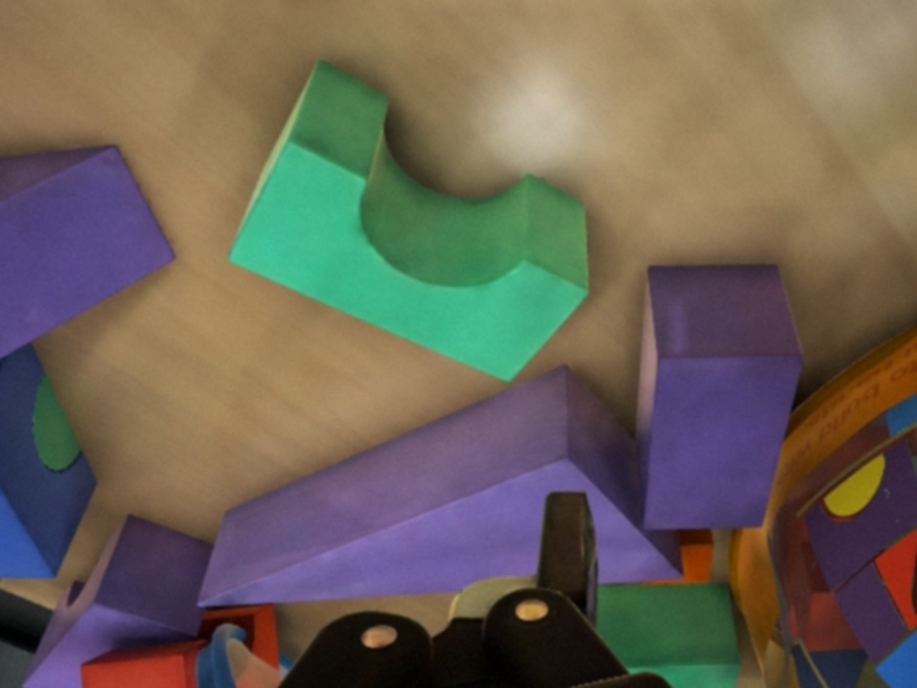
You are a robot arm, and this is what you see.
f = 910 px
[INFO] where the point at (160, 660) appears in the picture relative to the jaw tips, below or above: below
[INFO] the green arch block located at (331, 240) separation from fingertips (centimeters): 10.9
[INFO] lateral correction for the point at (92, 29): left
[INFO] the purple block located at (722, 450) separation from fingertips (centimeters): 9.0
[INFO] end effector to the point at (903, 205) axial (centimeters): 9.4
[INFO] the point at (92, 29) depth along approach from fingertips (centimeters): 6.6
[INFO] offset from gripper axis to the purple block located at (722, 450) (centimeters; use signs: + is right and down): [1.0, 2.0]
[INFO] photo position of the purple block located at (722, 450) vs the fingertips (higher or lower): higher
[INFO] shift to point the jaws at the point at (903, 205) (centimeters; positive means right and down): [5.7, -4.8]
